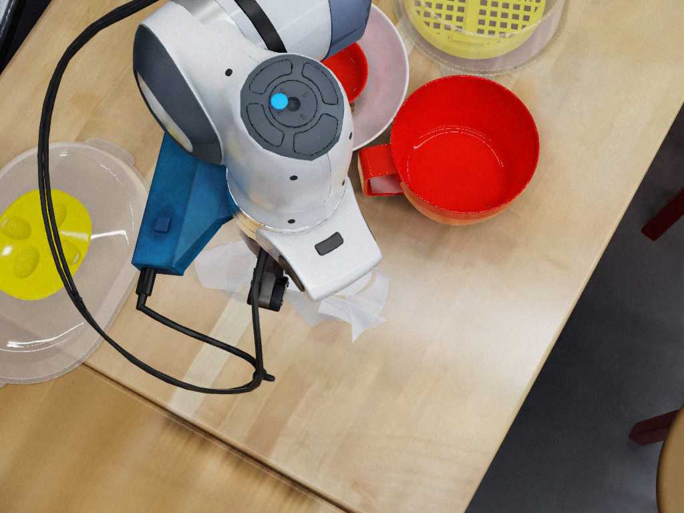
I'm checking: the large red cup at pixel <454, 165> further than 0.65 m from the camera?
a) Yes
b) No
a

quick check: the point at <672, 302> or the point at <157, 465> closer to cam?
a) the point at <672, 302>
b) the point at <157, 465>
b

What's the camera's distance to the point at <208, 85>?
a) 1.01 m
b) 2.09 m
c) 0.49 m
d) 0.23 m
a

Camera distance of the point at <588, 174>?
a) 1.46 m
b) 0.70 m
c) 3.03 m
a

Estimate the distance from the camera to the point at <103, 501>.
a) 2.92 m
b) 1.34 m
b

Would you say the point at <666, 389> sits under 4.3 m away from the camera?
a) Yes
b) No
a

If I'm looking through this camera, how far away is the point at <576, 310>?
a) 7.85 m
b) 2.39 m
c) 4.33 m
b

